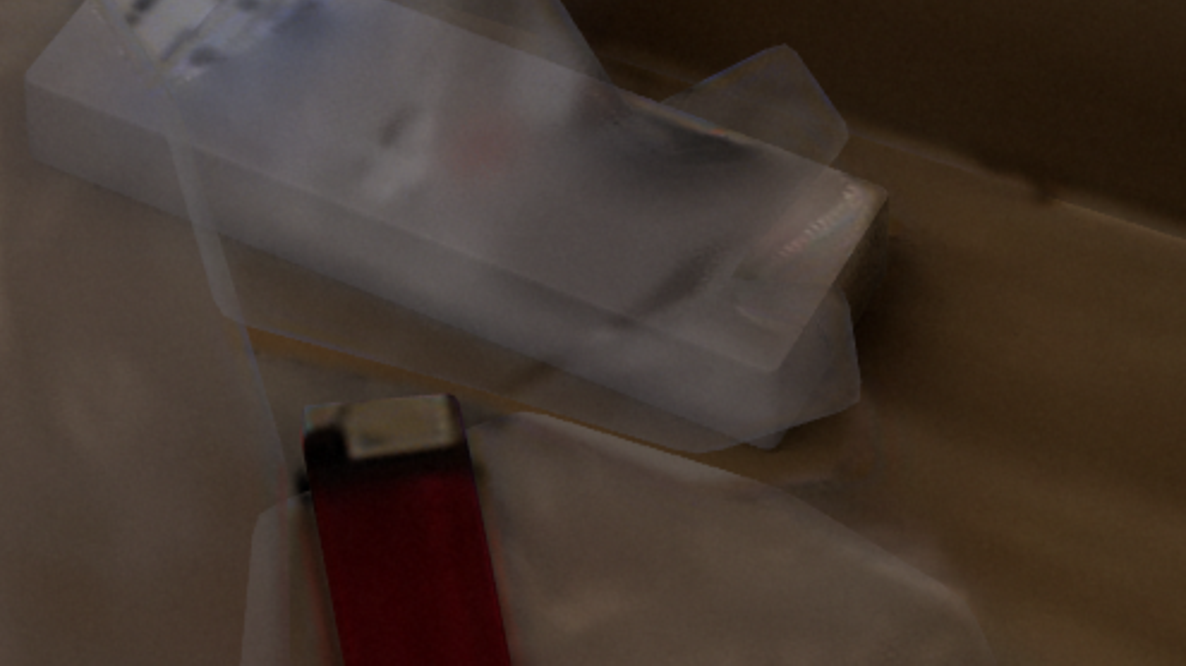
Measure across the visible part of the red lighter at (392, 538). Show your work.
Real size ≈ 2.1 cm
Endpoints: (323, 552), (483, 521)
Size in the image = √((483 − 323)² + (552 − 521)²) = 163 px
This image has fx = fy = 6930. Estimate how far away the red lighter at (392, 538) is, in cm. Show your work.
Distance from the camera = focal length × real size ÷ size in the image = 6930 × 2.1 ÷ 163 = 89.3 cm
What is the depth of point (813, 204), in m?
0.94
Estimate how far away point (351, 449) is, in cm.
91.3
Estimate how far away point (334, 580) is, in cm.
89.8
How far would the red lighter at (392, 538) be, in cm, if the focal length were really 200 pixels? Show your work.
Distance from the camera = focal length × real size ÷ size in the image = 200 × 2.1 ÷ 163 = 2.6 cm
